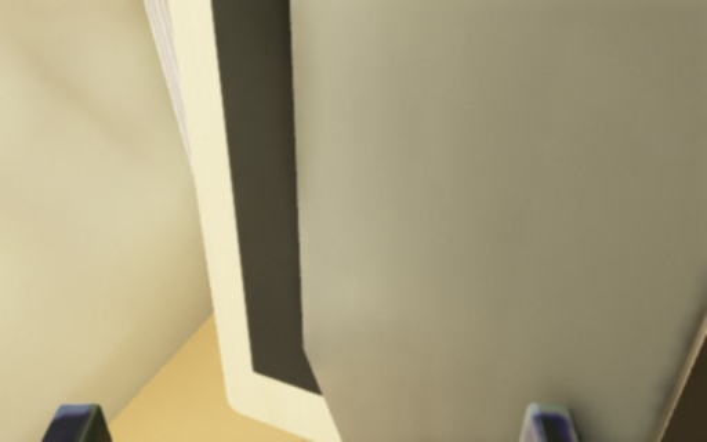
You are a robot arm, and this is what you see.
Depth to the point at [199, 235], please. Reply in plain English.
I'd estimate 158.8 cm.
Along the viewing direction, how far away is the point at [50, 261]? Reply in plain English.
It's 118.2 cm away.
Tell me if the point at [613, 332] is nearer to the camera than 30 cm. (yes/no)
Yes.
